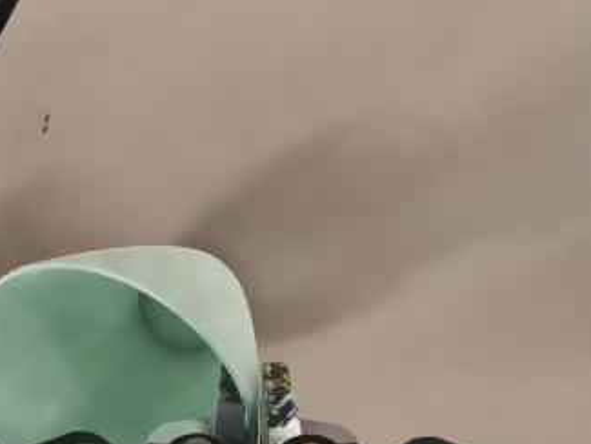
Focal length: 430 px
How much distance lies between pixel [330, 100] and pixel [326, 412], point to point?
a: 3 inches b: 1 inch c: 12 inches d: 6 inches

d: 6 inches

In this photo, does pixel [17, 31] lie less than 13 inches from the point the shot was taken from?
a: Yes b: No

a: Yes

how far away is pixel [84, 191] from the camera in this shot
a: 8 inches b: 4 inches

a: 8 inches

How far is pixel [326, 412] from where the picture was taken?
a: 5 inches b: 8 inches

b: 8 inches

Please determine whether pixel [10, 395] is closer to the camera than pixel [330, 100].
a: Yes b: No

a: Yes

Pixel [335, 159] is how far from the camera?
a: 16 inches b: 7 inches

b: 7 inches

